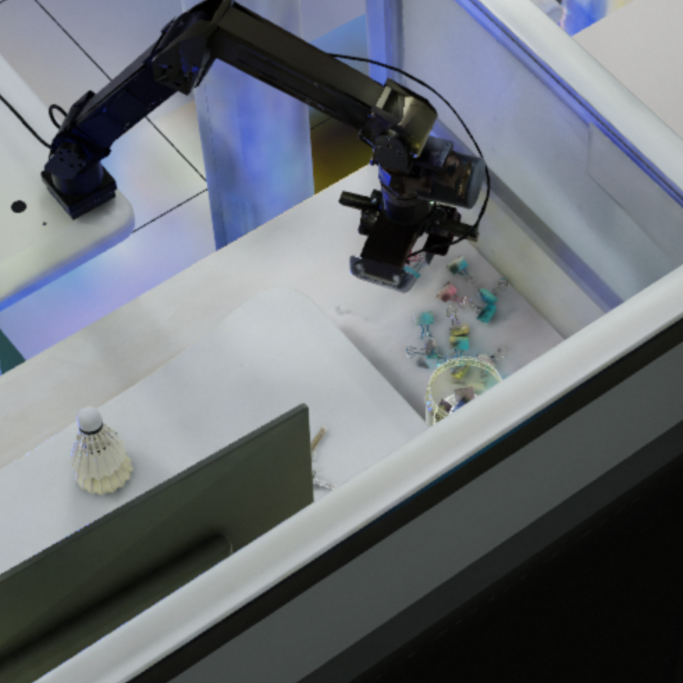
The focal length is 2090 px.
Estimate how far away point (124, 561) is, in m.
1.864
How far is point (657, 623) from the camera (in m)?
2.514
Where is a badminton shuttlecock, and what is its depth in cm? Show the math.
Pixel: (79, 459)
Edges: (75, 440), (125, 449)
Apparent span = sqrt((125 - 75)^2 + (449 - 440)^2) = 51 px
Real span ≈ 5.7 cm
Depth = focal length * real span / apparent span = 2090 * 5.7 / 51 = 233.6 cm
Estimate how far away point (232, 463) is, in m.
1.861
